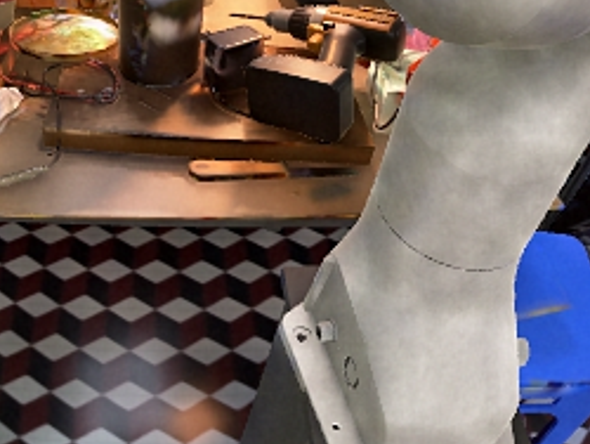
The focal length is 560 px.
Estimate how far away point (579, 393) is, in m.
0.571
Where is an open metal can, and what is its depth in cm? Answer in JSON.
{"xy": [147, 27], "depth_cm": 57.5}
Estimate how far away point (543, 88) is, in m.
0.259
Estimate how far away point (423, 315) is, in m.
0.314
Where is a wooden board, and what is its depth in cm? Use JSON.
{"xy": [175, 131], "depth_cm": 56.6}
